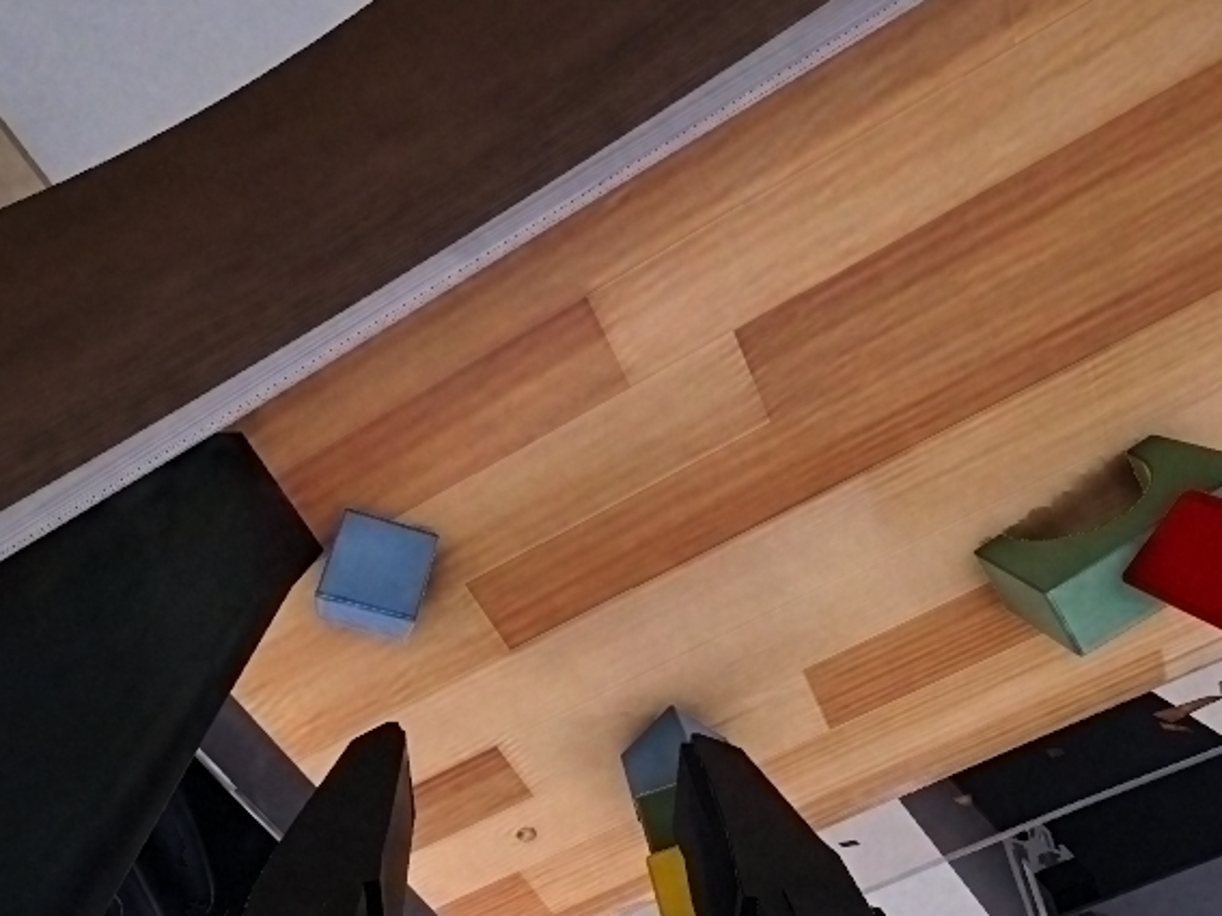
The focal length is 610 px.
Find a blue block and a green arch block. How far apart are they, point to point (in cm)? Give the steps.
Blue block: at (367, 585), depth ~ 17.4 cm
Green arch block: at (1035, 589), depth ~ 17.6 cm
Offset in the image plane ~ 19.2 cm
Depth offset = 17.6 - 17.4 = 0.2 cm
Distance = sqrt(offset in the image plane**2 + depth offset**2) = sqrt(19.2**2 + 0.2**2) = 19.2 cm
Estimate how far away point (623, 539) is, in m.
0.191
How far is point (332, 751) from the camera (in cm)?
21.5
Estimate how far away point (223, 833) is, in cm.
32.9
